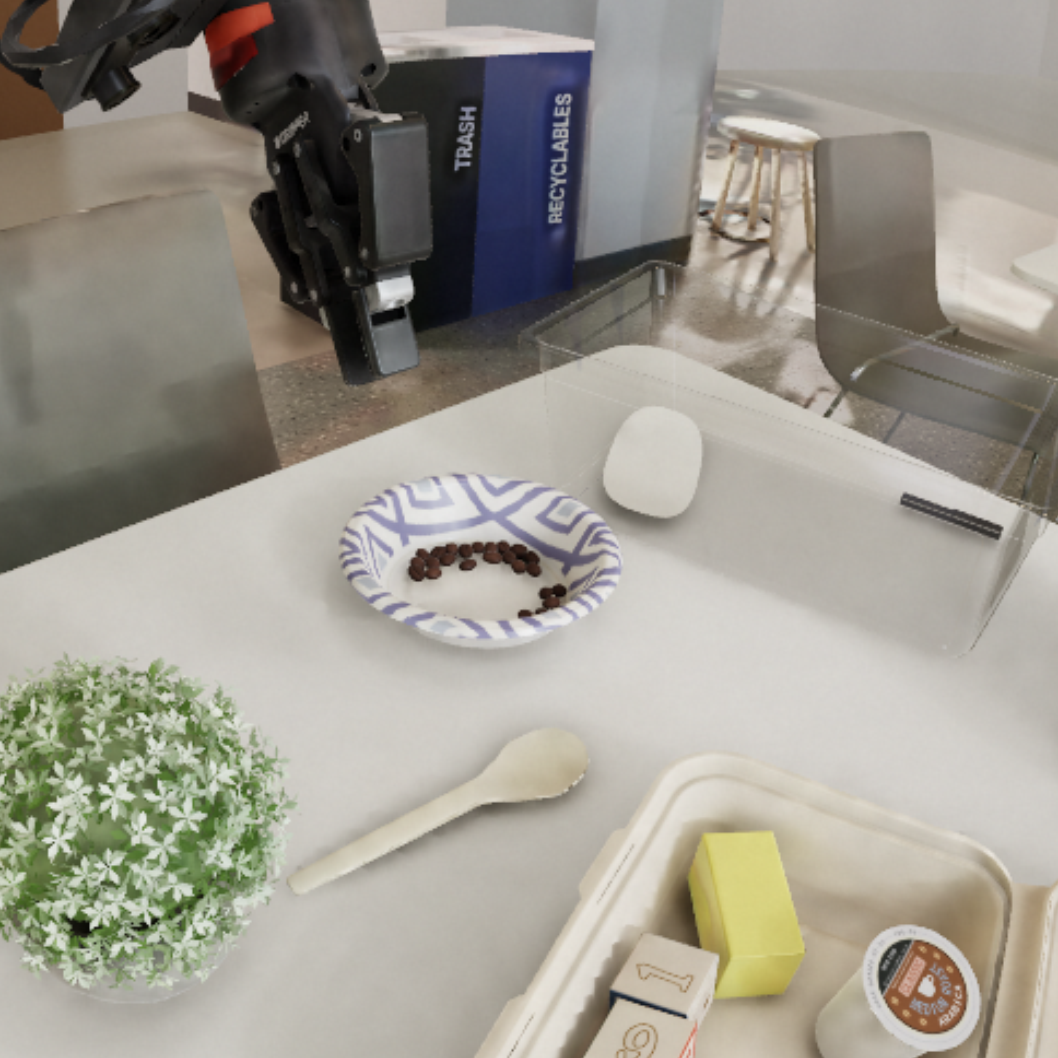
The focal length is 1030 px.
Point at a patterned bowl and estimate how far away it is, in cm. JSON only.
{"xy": [492, 624], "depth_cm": 48.3}
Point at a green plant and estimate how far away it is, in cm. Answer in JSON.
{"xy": [92, 895], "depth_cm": 27.8}
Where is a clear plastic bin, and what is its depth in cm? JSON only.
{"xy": [652, 431], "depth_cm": 57.1}
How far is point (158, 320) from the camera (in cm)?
106.5
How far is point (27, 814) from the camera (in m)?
0.281
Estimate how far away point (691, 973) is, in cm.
31.4
